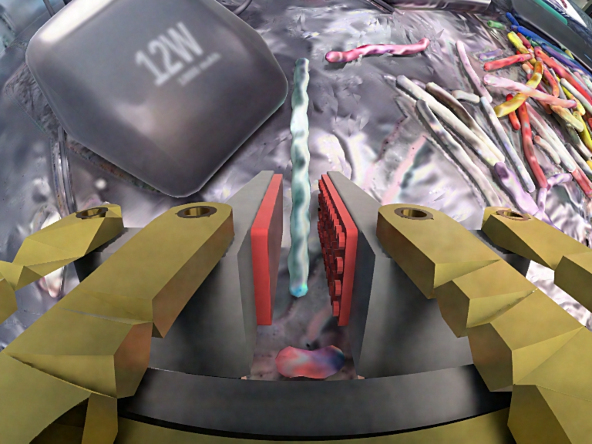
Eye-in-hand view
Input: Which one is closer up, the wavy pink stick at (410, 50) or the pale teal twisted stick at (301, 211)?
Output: pale teal twisted stick
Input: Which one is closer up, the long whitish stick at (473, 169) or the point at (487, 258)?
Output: point at (487, 258)
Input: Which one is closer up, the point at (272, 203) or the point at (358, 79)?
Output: point at (272, 203)
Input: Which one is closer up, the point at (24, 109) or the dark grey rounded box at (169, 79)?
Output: dark grey rounded box at (169, 79)
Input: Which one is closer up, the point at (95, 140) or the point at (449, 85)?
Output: point at (95, 140)
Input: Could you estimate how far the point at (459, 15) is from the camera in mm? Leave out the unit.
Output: 166
